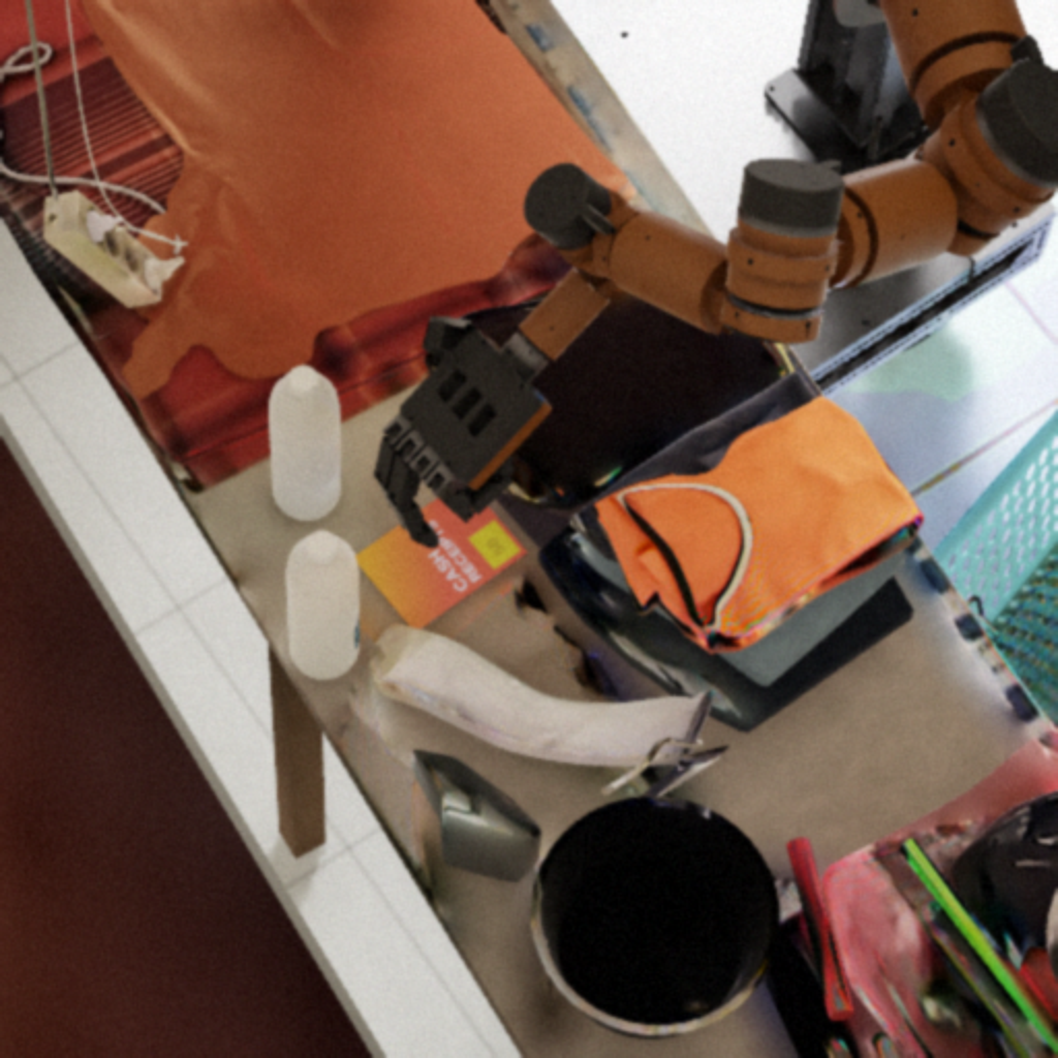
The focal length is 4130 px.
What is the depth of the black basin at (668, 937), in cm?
429.9
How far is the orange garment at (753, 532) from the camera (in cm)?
450.3
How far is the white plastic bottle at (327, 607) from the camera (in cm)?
430.2
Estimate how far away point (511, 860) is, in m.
4.310
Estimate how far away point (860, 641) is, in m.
4.408
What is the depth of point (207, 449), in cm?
456.1
